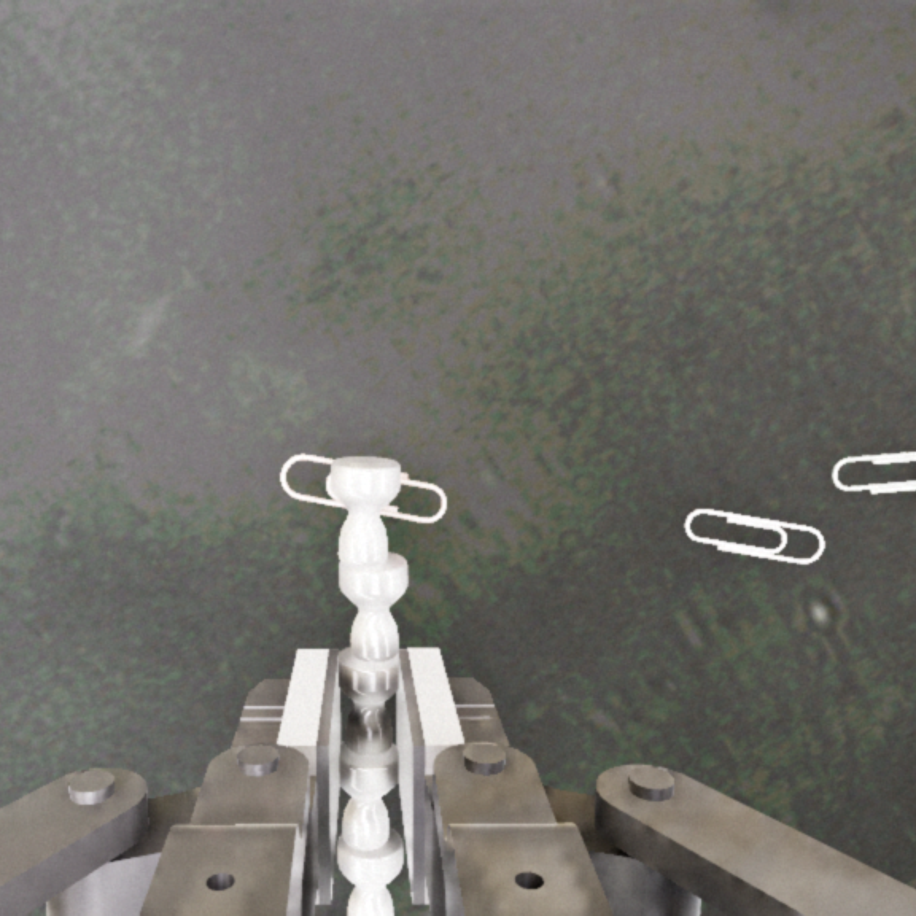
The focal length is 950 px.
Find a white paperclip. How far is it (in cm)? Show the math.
Location: (799, 527)
Endpoints: (685, 524), (823, 548)
Apparent size = sqrt((823 - 685)^2 + (548 - 524)^2) = 140 px
True size: about 2.8 cm
Distance from the camera = focal length * true size / apparent size = 950 * 2.8 / 140 = 19.0 cm
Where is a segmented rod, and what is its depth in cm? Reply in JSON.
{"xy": [360, 539], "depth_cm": 14.5}
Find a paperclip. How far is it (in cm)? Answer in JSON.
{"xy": [897, 489], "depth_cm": 18.4}
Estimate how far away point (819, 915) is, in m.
0.084
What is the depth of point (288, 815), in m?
0.101
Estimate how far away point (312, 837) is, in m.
0.113
